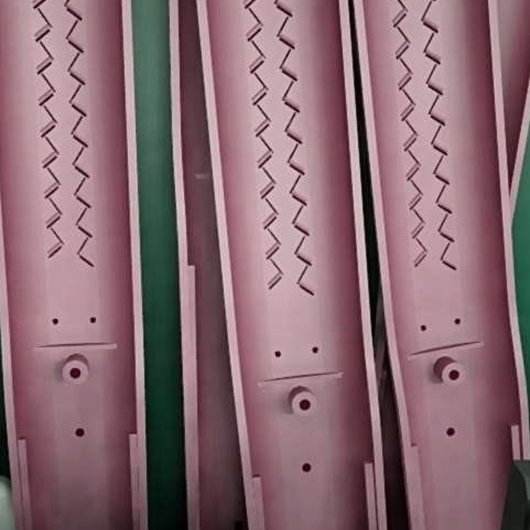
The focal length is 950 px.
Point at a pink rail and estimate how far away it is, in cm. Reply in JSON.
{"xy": [295, 79], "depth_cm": 18.9}
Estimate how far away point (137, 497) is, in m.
0.20
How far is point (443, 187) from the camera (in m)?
0.20
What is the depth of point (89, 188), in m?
0.20
